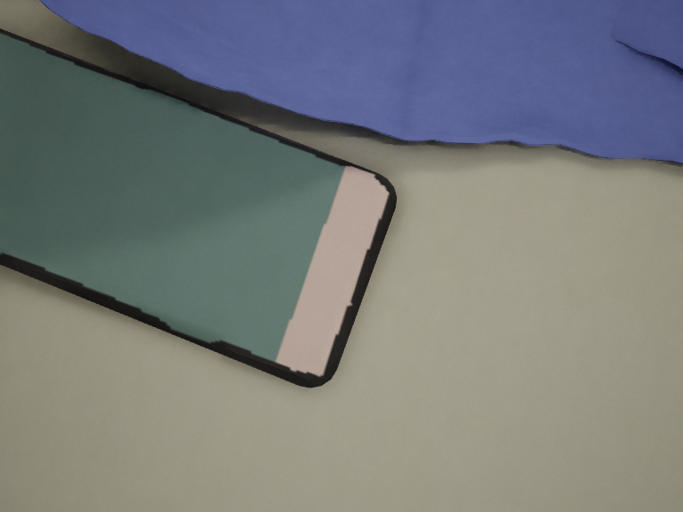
Between the smartphone near column 237, row 217 and the surface at column 108, row 36, how far is it in meters?

About 0.069 m.

How far away from the viewer does the smartphone near column 237, row 217 sit in meters?

About 0.217 m.

In this image, which is closer: the surface at column 525, row 41 or the surface at column 285, row 5?

The surface at column 285, row 5.

Give the depth of the surface at column 606, row 152 relative to the camera. [meters]

About 0.228 m.

